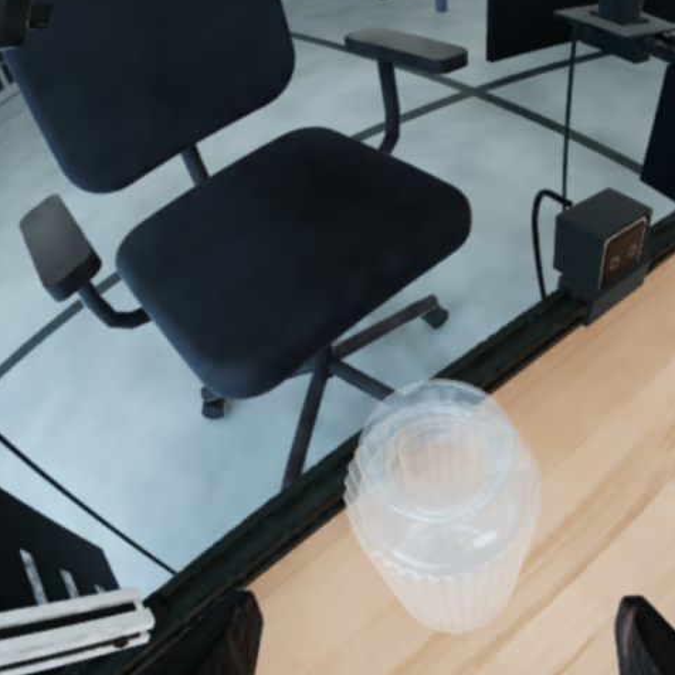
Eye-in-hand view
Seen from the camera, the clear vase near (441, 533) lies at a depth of 11.9 centimeters.
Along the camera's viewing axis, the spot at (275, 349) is 65.3 centimeters out.
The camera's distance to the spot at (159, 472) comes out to 119.2 centimeters.
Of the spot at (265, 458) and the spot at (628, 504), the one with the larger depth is the spot at (265, 458).
